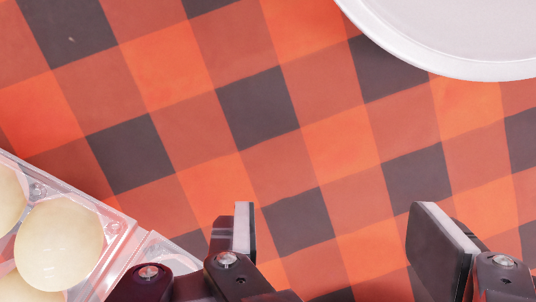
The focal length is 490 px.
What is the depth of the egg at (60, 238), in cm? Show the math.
True span ~ 4.7 cm
Opposite edges: (35, 288), (78, 204)
Span in the image = sqrt((78 - 35)**2 + (288 - 204)**2) = 94 px
Depth = focal length * true span / span in the image = 490 * 4.7 / 94 = 24.5 cm
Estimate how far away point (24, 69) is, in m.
0.267
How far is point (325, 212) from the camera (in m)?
0.317
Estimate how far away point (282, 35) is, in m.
0.274
